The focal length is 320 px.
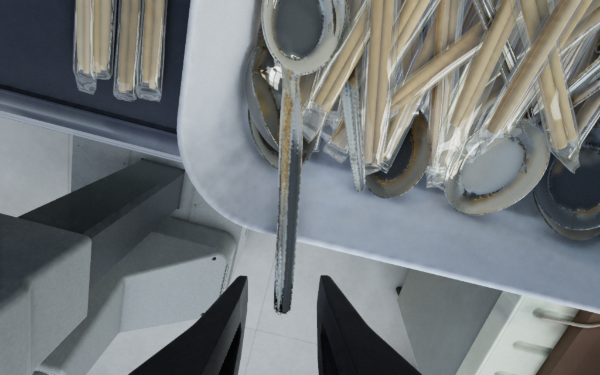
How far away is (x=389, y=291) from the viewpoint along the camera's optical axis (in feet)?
4.125

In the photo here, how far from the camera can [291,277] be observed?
4.44 inches

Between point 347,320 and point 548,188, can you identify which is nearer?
point 347,320

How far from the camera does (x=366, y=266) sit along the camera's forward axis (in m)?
1.227

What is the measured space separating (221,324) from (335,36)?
0.147 meters

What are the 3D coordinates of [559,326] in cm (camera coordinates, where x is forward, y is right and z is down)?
(63.2, 51.2, 27.3)

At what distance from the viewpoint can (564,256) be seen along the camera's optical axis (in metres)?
0.165

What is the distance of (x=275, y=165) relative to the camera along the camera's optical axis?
6.99 inches

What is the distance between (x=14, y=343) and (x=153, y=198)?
386mm

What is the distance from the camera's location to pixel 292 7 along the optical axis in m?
0.163

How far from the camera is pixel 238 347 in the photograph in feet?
0.318

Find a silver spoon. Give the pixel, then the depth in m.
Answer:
(312, 36), 0.168 m

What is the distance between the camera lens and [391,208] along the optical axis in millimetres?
168

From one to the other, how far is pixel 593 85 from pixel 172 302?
87.7 centimetres

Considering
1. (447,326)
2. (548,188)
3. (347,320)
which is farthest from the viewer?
(447,326)

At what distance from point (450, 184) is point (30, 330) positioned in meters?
0.499

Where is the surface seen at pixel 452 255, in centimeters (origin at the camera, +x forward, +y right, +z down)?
(13.7, 6.5, 2.9)

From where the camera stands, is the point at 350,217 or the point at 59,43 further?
the point at 59,43
